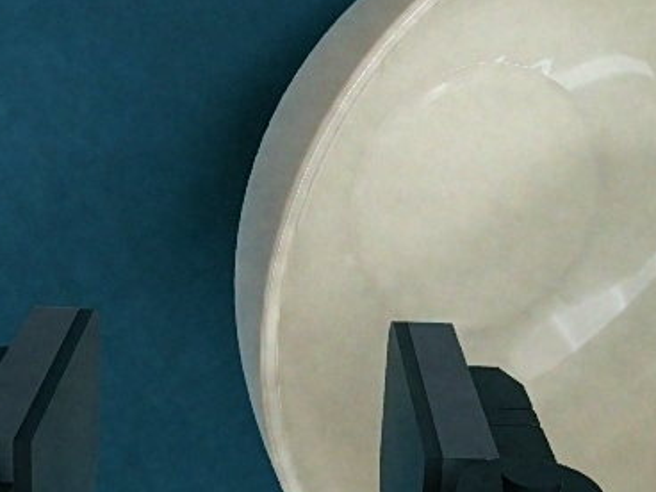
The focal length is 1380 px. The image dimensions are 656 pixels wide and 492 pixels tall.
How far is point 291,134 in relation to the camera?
177mm

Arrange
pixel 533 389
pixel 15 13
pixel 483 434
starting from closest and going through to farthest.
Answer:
pixel 483 434 → pixel 15 13 → pixel 533 389

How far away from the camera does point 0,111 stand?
21.3 cm

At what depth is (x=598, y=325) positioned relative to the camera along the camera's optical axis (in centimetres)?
25.4

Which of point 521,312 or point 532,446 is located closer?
point 532,446

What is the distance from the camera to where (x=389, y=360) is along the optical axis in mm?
154

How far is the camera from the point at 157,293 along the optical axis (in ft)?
0.760

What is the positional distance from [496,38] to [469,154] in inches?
0.81

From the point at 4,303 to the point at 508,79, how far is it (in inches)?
3.65

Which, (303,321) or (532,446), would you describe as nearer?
(532,446)

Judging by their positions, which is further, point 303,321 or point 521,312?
point 521,312

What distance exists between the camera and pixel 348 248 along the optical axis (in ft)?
0.770

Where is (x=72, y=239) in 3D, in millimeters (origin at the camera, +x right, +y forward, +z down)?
(-41, 223, -1)

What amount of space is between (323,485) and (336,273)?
39mm

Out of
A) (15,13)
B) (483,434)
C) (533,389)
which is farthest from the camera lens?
(533,389)

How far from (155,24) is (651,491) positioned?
11.6cm

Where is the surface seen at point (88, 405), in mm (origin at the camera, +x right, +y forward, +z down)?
(-26, 150, 17)

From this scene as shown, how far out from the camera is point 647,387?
0.250 meters

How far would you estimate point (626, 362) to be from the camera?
9.94 inches

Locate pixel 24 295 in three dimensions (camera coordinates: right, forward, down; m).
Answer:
(-0.049, 0.223, 0.008)

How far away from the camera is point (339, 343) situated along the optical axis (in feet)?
0.768

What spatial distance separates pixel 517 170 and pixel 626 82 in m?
0.024

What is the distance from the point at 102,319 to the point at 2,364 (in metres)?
0.095
